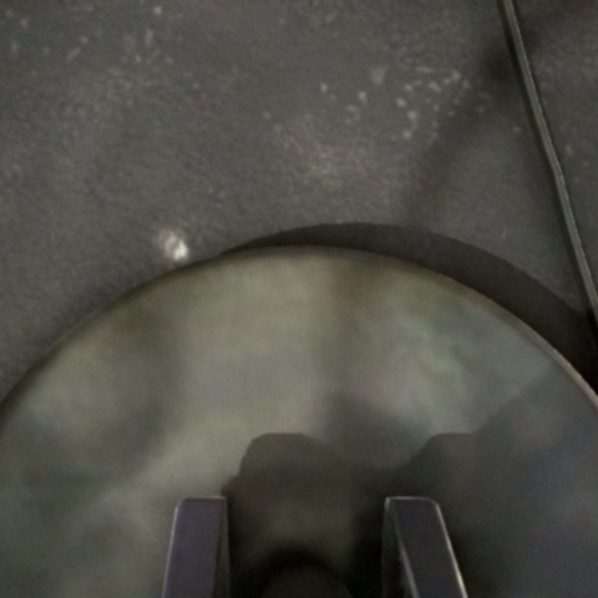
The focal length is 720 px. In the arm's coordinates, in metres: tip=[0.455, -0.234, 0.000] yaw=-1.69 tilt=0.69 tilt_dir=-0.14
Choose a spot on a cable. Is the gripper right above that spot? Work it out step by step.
Cable: at (561, 203)
Going straight down, the gripper lands at: (304, 540)
Error right in the image ≈ 0.055 m
Error up in the image ≈ 0.063 m
Image right, in the arm's axes = (cos(yaw), sin(yaw)) = (cos(-1.69), sin(-1.69)) = (-0.119, -0.993)
Image up, in the arm's axes = (-sin(yaw), cos(yaw)) = (0.993, -0.119)
Move = error right · image right + error up · image up = 0.055 · (-0.119, -0.993) + 0.063 · (0.993, -0.119) = (0.056, -0.062) m
New position = tip + move = (0.455, -0.234) + (0.056, -0.062) = (0.511, -0.296) m
Distance to move = √(0.056² + (-0.062)²) = 0.084 m
Lined up (within 0.02 m)? 0.084 ≥ 0.02, so no
